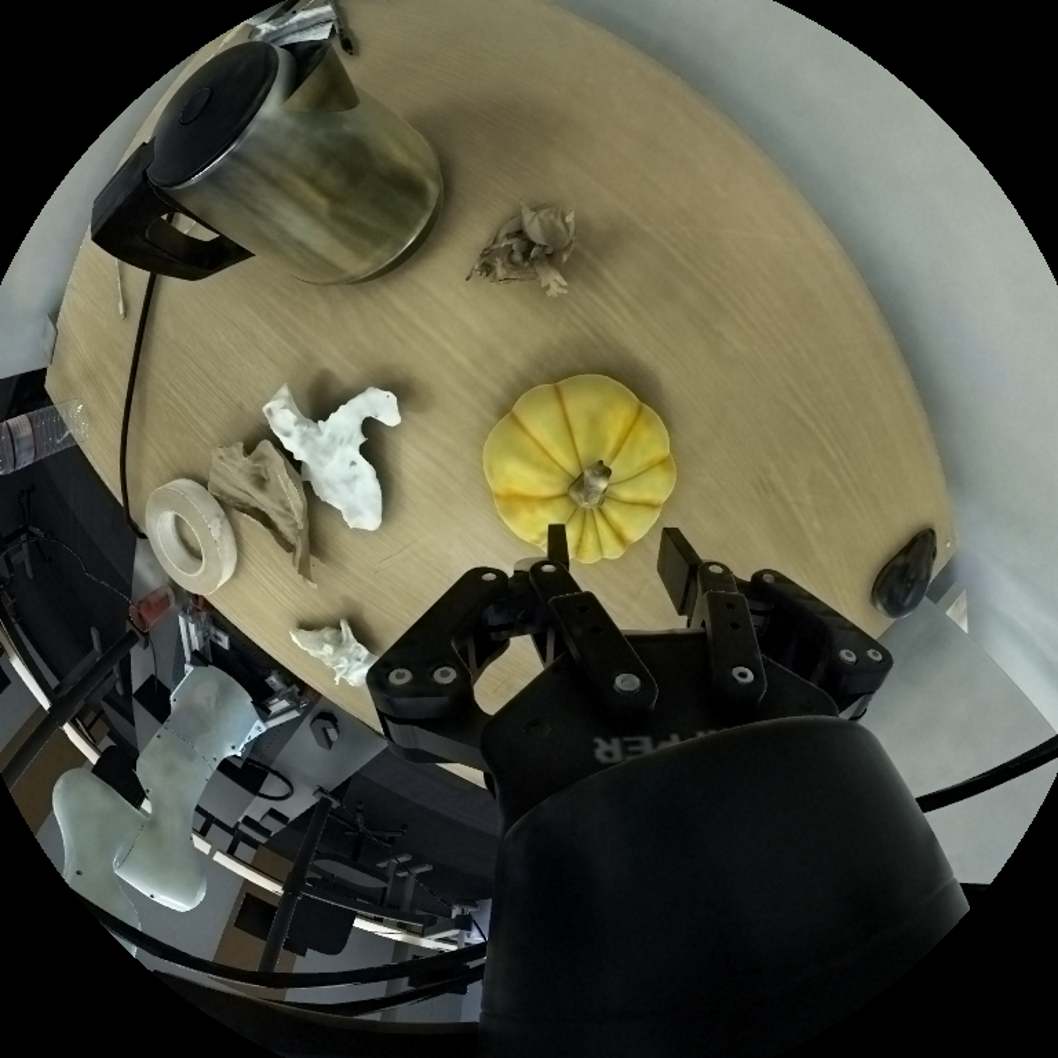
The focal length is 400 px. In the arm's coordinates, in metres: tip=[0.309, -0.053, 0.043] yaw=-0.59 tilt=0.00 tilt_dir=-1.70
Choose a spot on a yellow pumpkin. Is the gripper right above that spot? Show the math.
Yellow pumpkin: at (579, 445)
Going straight down, the gripper lands at: (596, 502)
Error right in the image ≈ -0.009 m
Error up in the image ≈ 0.026 m
Image right, in the arm's axes = (cos(yaw), sin(yaw)) = (cos(-0.59), sin(-0.59)) = (0.831, -0.556)
Image up, in the arm's axes = (-sin(yaw), cos(yaw)) = (0.556, 0.831)
Move = error right · image right + error up · image up = -0.009 · (0.831, -0.556) + 0.026 · (0.556, 0.831) = (0.007, 0.027) m
Target = tip + move = (0.309, -0.053) + (0.007, 0.027) = (0.316, -0.026) m
Distance to move = √(0.007² + 0.027²) = 0.028 m
Lined up (within 0.02 m)? 0.028 ≥ 0.02, so no
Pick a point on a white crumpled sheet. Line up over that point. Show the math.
White crumpled sheet: at (332, 440)
Going straight down, the gripper lands at: (596, 502)
Error right in the image ≈ -0.191 m
Error up in the image ≈ 0.026 m
Image right, in the arm's axes = (cos(yaw), sin(yaw)) = (cos(-0.59), sin(-0.59)) = (0.831, -0.556)
Image up, in the arm's axes = (-sin(yaw), cos(yaw)) = (0.556, 0.831)
Move = error right · image right + error up · image up = -0.191 · (0.831, -0.556) + 0.026 · (0.556, 0.831) = (-0.144, 0.128) m
Target = tip + move = (0.309, -0.053) + (-0.144, 0.128) = (0.165, 0.075) m
Distance to move = √((-0.144)² + 0.128²) = 0.193 m
Lined up before moving (within 0.02 m)? 0.193 ≥ 0.02, so no
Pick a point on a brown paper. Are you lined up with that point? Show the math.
Brown paper: at (283, 507)
Going straight down, the gripper lands at: (596, 502)
Error right in the image ≈ -0.263 m
Error up in the image ≈ -0.034 m
Image right, in the arm's axes = (cos(yaw), sin(yaw)) = (cos(-0.59), sin(-0.59)) = (0.831, -0.556)
Image up, in the arm's axes = (-sin(yaw), cos(yaw)) = (0.556, 0.831)
Move = error right · image right + error up · image up = -0.263 · (0.831, -0.556) + (-0.034) · (0.556, 0.831) = (-0.237, 0.118) m
Target = tip + move = (0.309, -0.053) + (-0.237, 0.118) = (0.072, 0.065) m
Distance to move = √((-0.237)² + 0.118²) = 0.265 m
Lined up (within 0.02 m)? 0.265 ≥ 0.02, so no
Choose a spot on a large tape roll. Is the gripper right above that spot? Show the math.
Large tape roll: at (221, 557)
Going straight down, the gripper lands at: (596, 502)
Error right in the image ≈ -0.353 m
Error up in the image ≈ -0.081 m
Image right, in the arm's axes = (cos(yaw), sin(yaw)) = (cos(-0.59), sin(-0.59)) = (0.831, -0.556)
Image up, in the arm's axes = (-sin(yaw), cos(yaw)) = (0.556, 0.831)
Move = error right · image right + error up · image up = -0.353 · (0.831, -0.556) + (-0.081) · (0.556, 0.831) = (-0.338, 0.129) m
Target = tip + move = (0.309, -0.053) + (-0.338, 0.129) = (-0.029, 0.076) m
Distance to move = √((-0.338)² + 0.129²) = 0.362 m
Lined up (within 0.02 m)? 0.362 ≥ 0.02, so no
